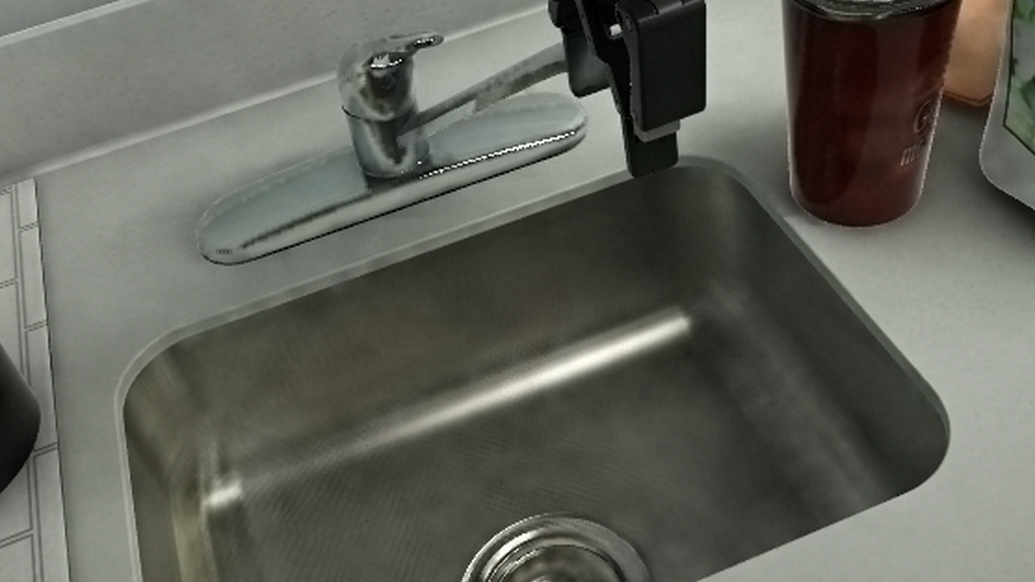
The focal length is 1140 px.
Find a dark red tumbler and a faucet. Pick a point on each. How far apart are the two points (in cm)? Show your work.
Dark red tumbler: pixel (876, 168), depth ≈ 59.8 cm
Faucet: pixel (400, 147), depth ≈ 68.6 cm
Difference across the image ≈ 25.7 cm
Depth difference = 68.6 − 59.8 = 8.8 cm
Straight-line distance = √(difference across the image² + depth difference²) = √(25.7² + 8.8²) = 27.2 cm
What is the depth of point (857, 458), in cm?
67.2
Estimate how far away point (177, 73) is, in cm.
78.8
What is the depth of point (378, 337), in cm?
72.2
